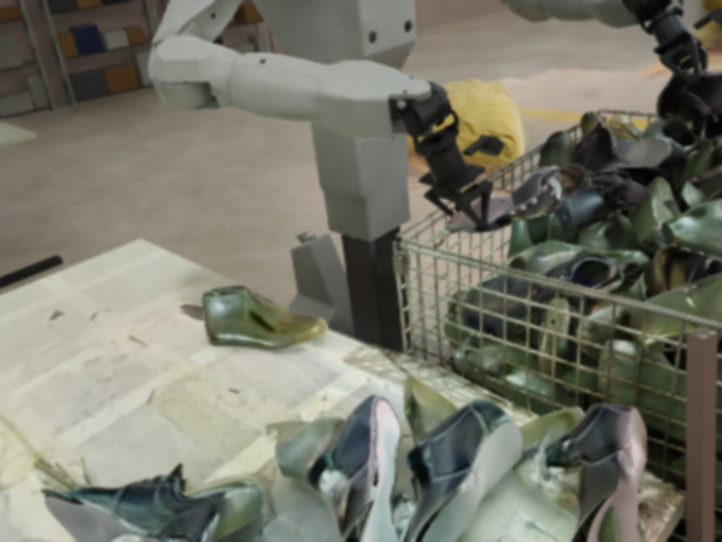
Based on this photo, what's the distance between the spot at (354,191) and the grey wire basket at (402,270) in m? No need to be exact.
Answer:
0.4m
Let me know whether the spot at (354,191) is farther from the camera than 3m. True or false?
Answer:
False
Next: the grey wire basket at (402,270) or the spot at (313,298), which is closer to the camera?
Answer:
The grey wire basket at (402,270)
What depth would a depth sensor at the camera report for the spot at (322,285) in m? No need to be exact.
Answer:
2.1m
